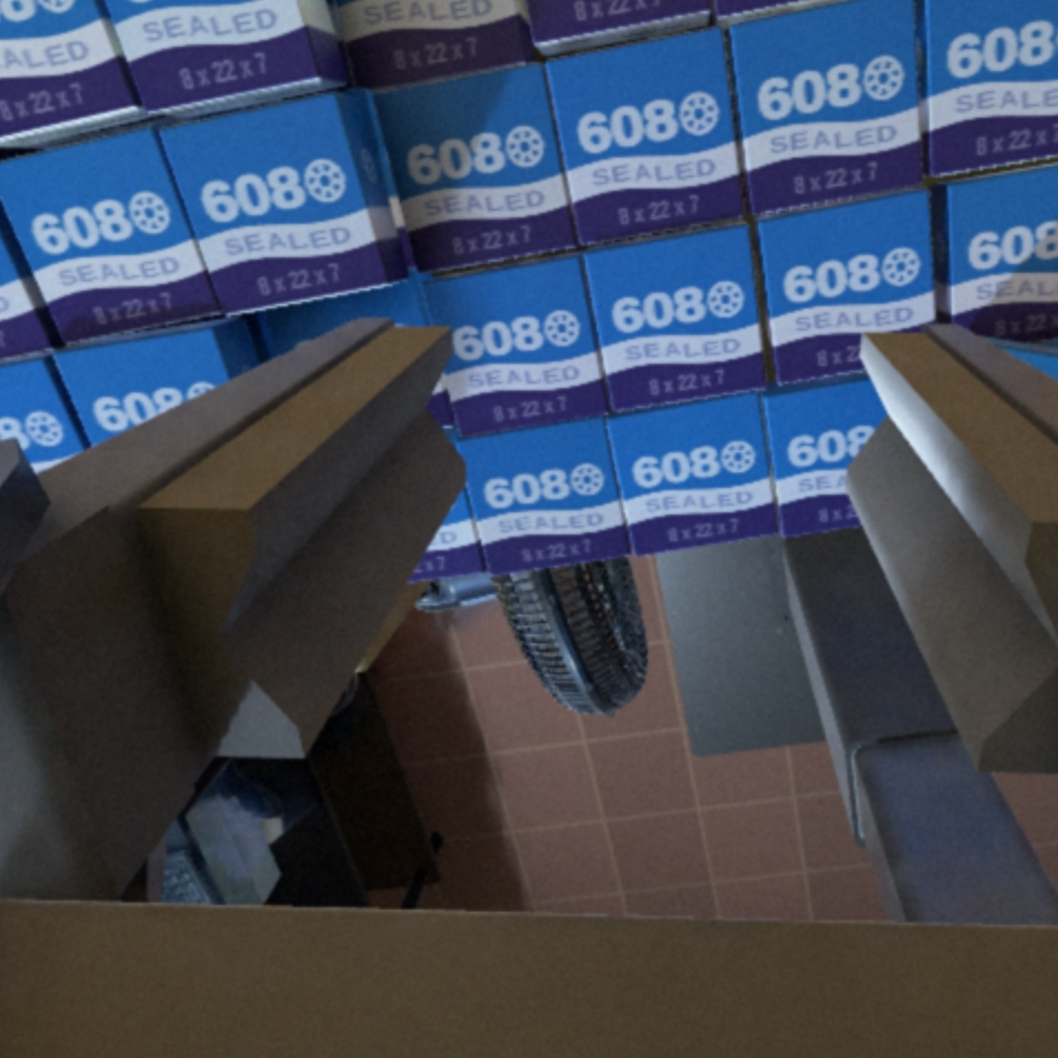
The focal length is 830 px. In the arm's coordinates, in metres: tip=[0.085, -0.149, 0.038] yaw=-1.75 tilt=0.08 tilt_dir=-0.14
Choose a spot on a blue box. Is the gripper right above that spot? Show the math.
Blue box: at (265, 234)
Spot straight below the gripper: (664, 325)
Offset right in the image ≈ -0.080 m
Offset up in the image ≈ 0.019 m
Image right, in the arm's axes = (cos(yaw), sin(yaw)) = (cos(-1.75), sin(-1.75)) = (-0.178, -0.984)
Image up, in the arm's axes = (-sin(yaw), cos(yaw)) = (0.984, -0.178)
Move = offset right × image right + offset up × image up = -0.080 × (-0.178, -0.984) + 0.019 × (0.984, -0.178) = (0.033, 0.075) m
Goal = tip + move = (0.085, -0.149) + (0.033, 0.075) = (0.118, -0.074) m
Distance to move = √(0.033² + 0.075²) = 0.082 m
Lined up (within 0.02 m)? 0.082 ≥ 0.02, so no
